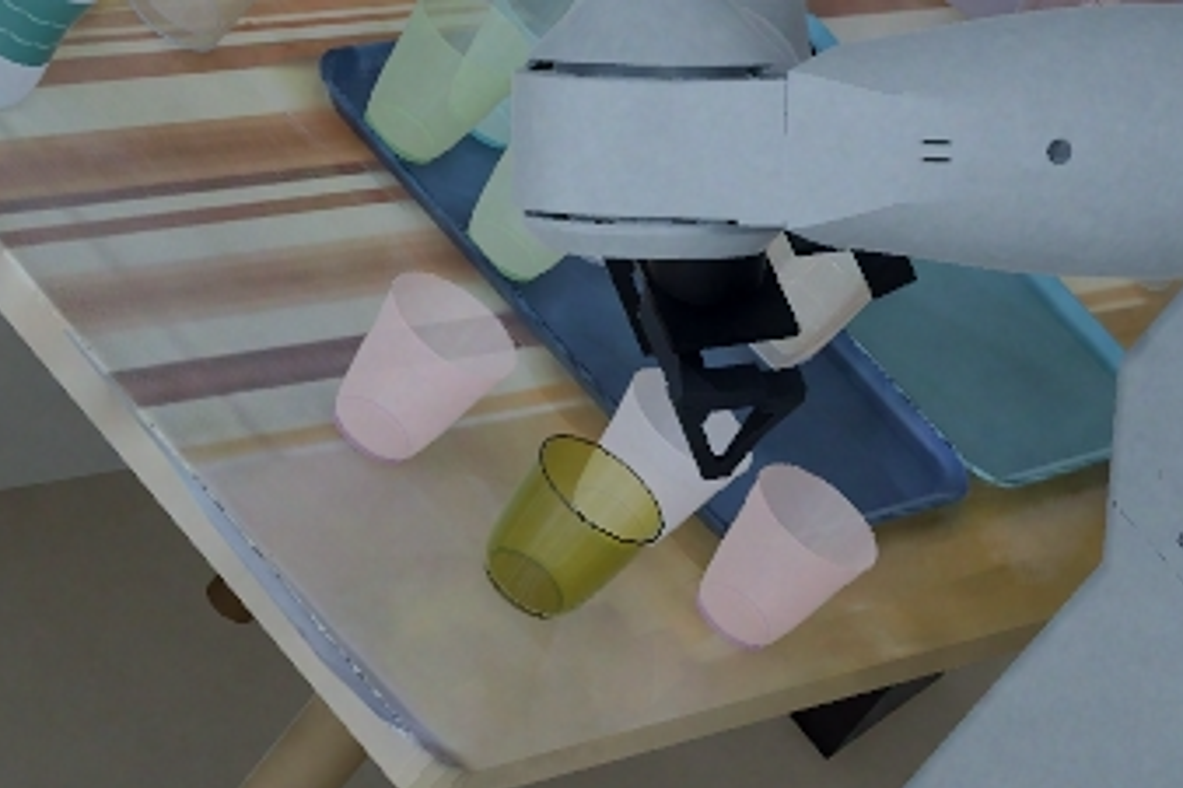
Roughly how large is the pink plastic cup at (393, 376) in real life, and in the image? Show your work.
True size: about 9.4 cm
Opposite edges: (336, 425), (479, 304)
Size in pixels = sqrt((479 - 336)^2 + (425 - 304)^2) = 187 px
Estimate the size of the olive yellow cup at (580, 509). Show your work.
True size: about 9.2 cm
Opposite edges: (499, 591), (625, 464)
Size in pixels = sqrt((625 - 499)^2 + (591 - 464)^2) = 179 px
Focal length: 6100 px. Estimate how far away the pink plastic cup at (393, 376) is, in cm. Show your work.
Depth = focal length * true size / size in pixels = 6100 * 9.4 / 187 = 306.6 cm
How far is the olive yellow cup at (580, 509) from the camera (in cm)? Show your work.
Depth = focal length * true size / size in pixels = 6100 * 9.2 / 179 = 313.5 cm
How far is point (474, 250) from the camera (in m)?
3.193
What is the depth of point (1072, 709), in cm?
294.3
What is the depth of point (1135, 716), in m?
2.924
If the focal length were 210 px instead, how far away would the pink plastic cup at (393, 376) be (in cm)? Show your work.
Depth = focal length * true size / size in pixels = 210 * 9.4 / 187 = 10.6 cm
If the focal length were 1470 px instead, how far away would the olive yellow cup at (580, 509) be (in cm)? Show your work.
Depth = focal length * true size / size in pixels = 1470 * 9.2 / 179 = 75.6 cm
